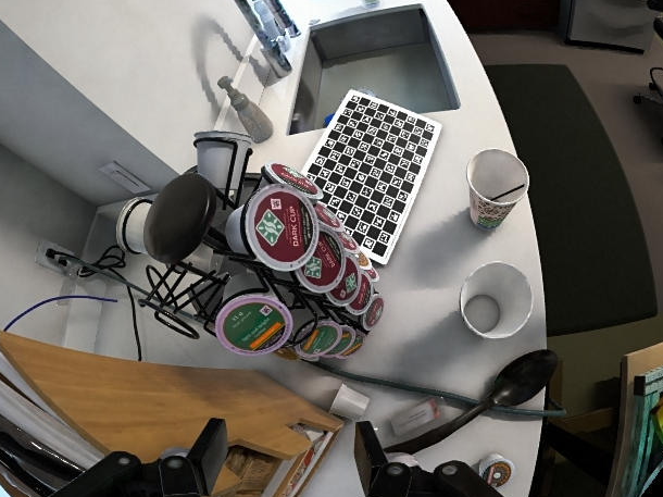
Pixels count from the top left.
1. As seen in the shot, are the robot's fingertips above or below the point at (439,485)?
above
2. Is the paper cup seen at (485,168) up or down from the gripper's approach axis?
up
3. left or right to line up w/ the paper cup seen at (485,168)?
right
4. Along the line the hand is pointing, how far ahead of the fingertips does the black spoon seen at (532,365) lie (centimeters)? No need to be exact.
18 centimeters
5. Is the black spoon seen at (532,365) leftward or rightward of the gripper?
right
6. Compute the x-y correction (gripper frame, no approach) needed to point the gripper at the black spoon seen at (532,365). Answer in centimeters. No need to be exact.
right by 32 centimeters, down by 7 centimeters
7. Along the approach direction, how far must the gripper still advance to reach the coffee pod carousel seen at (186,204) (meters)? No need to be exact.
0.04 meters
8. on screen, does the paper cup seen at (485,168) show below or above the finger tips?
above
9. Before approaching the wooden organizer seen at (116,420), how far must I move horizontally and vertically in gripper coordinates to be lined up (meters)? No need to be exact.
left by 0.13 meters, down by 0.03 meters
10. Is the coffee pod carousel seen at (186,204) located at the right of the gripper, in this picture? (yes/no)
no
